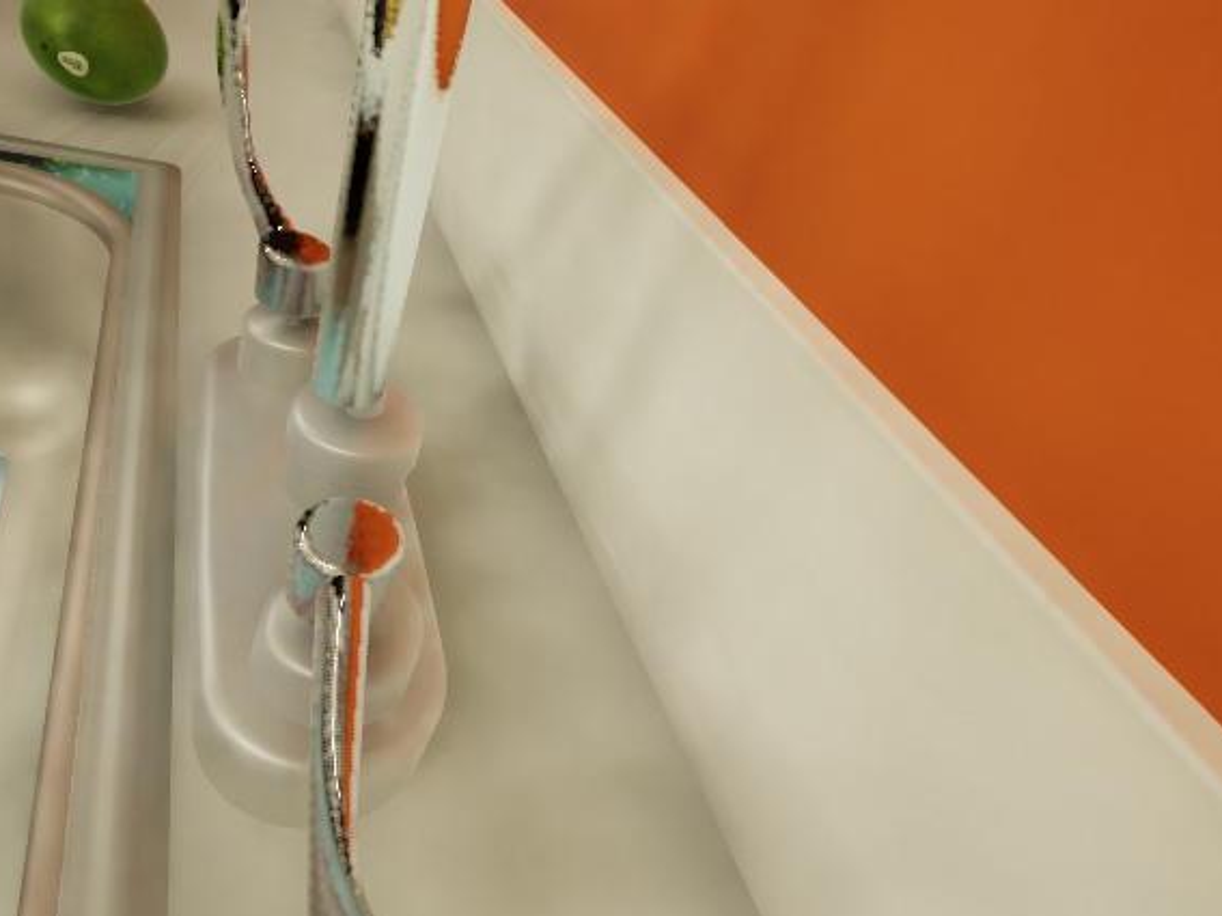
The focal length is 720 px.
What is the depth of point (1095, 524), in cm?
11.8
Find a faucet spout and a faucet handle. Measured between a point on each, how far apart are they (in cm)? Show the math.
Faucet spout: pixel (410, 72), depth: about 11.8 cm
Faucet handle: pixel (341, 585), depth: about 11.8 cm
Gap across the image: about 8.4 cm
Depth gap = 11.8 - 11.8 = 0.0 cm
Total distance = sqrt(gap across the image^2 + depth gap^2) = sqrt(8.4^2 + 0.0^2) = 8.4 cm
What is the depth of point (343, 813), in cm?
9.2
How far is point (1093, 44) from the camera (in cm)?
11.9
